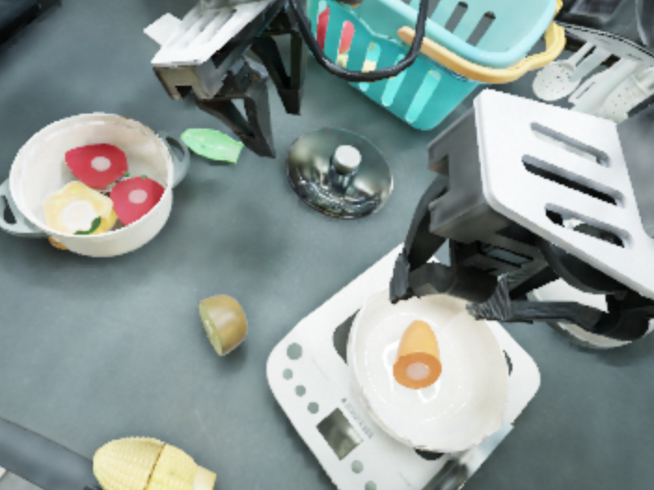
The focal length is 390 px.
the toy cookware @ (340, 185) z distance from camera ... 39.1 cm
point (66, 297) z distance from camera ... 29.7 cm
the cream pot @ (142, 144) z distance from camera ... 33.3 cm
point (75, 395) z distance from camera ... 27.2 cm
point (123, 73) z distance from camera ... 40.3 cm
